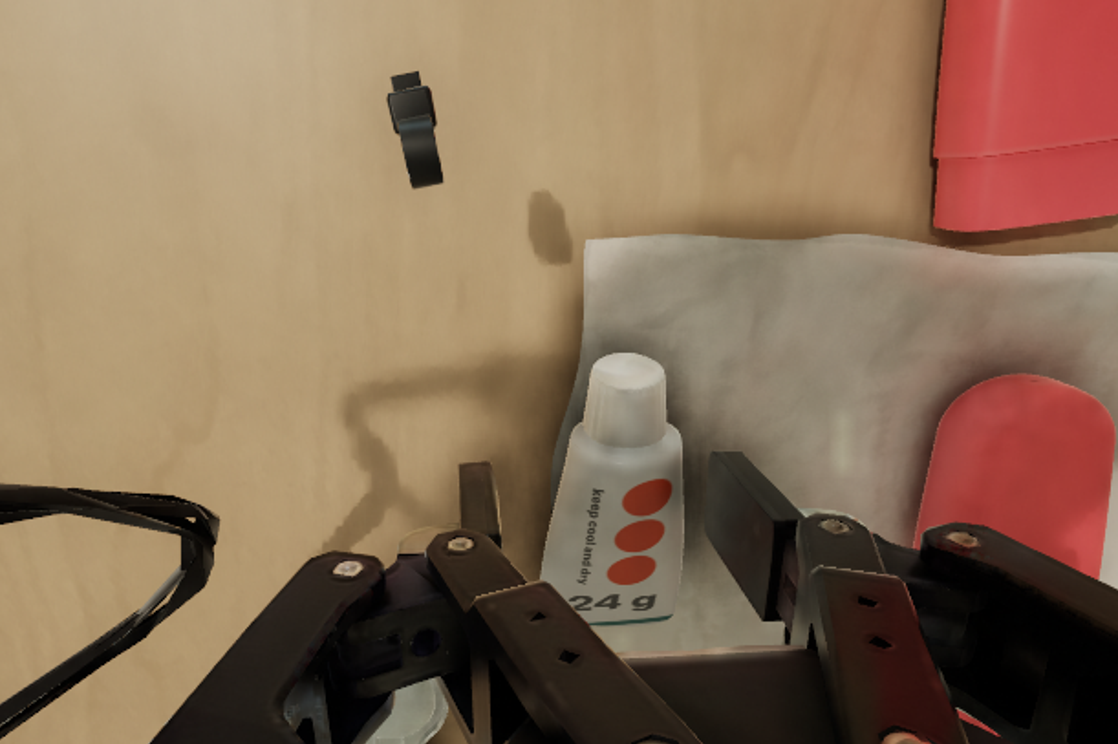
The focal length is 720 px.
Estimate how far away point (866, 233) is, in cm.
16.5
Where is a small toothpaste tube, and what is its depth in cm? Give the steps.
Location: (635, 551)
Edges: (549, 524), (684, 524)
Apparent size = 684 - 549 = 135 px
Actual size ≈ 3.3 cm
Distance = focal length × actual size / apparent size = 720 × 3.3 / 135 = 17.6 cm
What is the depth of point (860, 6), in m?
0.149
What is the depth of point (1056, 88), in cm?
13.7
